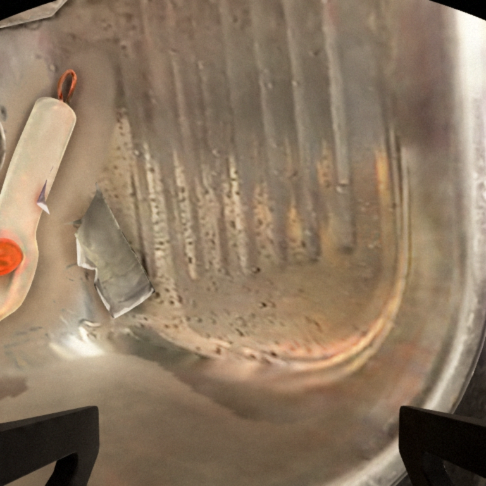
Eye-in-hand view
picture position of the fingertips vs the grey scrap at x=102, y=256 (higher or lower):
lower
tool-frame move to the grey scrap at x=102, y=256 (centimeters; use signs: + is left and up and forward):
[11, 3, 18]
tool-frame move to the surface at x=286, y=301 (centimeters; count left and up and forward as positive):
[-3, 0, 15]
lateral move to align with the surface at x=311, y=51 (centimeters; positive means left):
-4
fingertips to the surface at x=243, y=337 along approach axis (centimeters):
16
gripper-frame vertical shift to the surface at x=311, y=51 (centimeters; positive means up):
16
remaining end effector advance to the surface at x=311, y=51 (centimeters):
13
